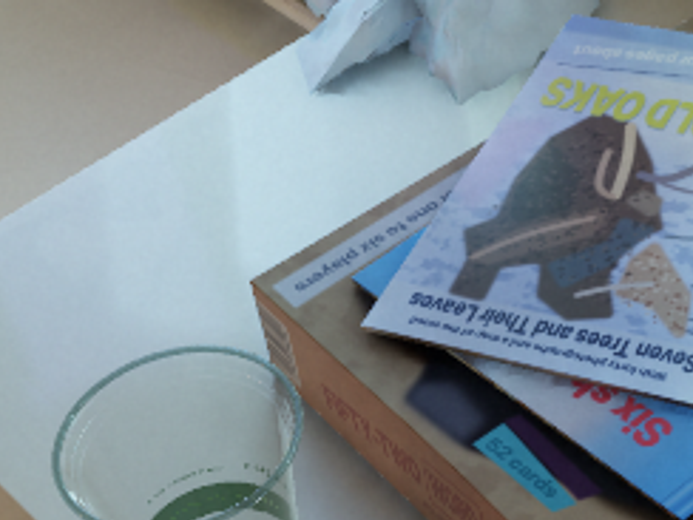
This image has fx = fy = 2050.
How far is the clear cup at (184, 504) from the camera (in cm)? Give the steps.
True span ~ 8.6 cm
Edge pixels: (68, 506), (295, 503)
Apparent span = sqrt((295 - 68)**2 + (506 - 503)**2) = 227 px
Distance from the camera = focal length * true span / apparent span = 2050 * 8.6 / 227 = 77.7 cm
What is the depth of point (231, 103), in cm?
108.5
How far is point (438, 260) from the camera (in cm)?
88.5
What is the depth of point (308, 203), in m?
1.020
